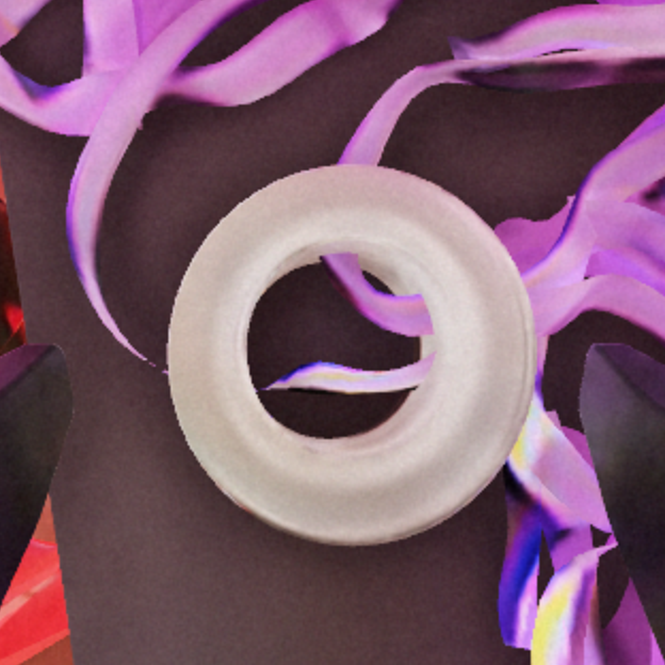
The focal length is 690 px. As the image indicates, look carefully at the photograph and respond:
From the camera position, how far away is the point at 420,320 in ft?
0.32

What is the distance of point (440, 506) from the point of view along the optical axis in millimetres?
87

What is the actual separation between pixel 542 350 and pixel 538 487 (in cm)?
2.0

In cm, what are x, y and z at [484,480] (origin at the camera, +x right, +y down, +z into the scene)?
(1.9, 1.8, 8.7)

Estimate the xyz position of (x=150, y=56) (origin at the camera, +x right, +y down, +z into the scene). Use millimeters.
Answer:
(-27, -40, 99)

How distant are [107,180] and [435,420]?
61mm

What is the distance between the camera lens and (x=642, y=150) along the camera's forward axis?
4.28 inches

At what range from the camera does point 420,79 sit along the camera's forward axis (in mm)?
105

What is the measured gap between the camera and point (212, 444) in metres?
0.09

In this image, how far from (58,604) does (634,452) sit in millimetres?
760

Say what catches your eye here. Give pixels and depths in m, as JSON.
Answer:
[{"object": "tape roll", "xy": [438, 252], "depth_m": 0.090}]

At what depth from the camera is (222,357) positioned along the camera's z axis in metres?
0.09

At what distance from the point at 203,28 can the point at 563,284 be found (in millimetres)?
67

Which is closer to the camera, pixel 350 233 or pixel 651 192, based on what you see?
pixel 350 233

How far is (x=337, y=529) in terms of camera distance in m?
0.09

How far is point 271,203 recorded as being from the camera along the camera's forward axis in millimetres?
93
